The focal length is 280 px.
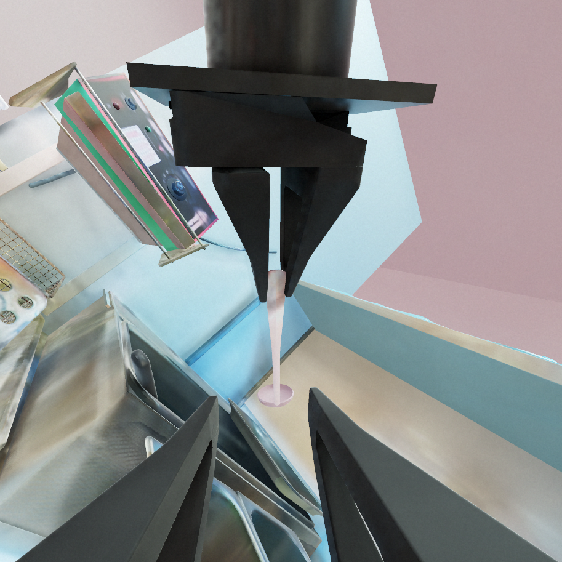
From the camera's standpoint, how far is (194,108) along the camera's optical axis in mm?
86

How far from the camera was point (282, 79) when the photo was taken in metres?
0.088

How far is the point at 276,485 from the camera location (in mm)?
510

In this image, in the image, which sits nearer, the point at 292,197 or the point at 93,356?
the point at 292,197

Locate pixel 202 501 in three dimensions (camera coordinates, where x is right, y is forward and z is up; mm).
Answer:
(-23, 81, -66)

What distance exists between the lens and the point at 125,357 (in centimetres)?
37.0

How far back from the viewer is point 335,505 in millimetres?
80

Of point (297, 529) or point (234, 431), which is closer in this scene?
point (297, 529)

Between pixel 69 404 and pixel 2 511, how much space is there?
0.100 meters

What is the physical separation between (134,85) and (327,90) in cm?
6.0

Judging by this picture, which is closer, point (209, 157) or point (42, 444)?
point (209, 157)

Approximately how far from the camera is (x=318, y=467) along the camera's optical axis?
0.089 metres

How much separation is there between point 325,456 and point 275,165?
0.329ft

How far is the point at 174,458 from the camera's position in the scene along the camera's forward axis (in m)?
0.063

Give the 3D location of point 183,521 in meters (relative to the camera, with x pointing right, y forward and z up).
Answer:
(-0.028, 0.078, -0.068)

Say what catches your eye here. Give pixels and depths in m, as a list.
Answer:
- pink spoon [268,393]: 0.265 m

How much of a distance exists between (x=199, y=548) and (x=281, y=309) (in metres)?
0.114

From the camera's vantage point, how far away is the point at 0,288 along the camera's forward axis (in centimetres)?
44.4
